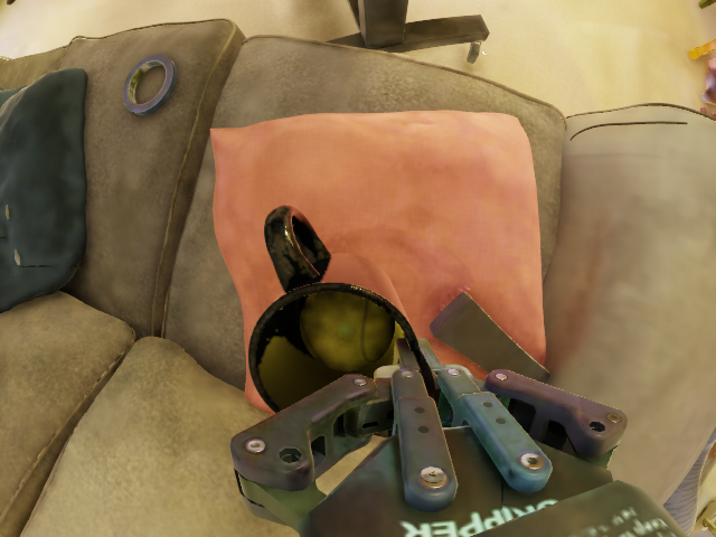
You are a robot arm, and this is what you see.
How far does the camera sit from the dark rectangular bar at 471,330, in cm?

31.0

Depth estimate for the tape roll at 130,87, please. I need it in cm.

39.3

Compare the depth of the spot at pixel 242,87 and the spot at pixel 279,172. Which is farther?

spot at pixel 242,87

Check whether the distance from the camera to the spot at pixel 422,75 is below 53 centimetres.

yep

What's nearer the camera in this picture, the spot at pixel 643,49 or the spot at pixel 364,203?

spot at pixel 364,203

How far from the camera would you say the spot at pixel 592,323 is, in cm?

31.0

